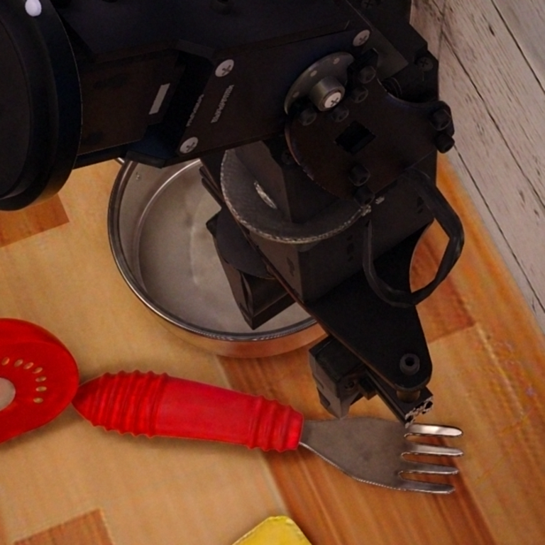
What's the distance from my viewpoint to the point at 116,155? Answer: Roughly 35.2 cm from the viewpoint.
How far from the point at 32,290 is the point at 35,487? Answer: About 7.6 cm apart.
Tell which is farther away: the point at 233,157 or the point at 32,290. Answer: The point at 32,290.
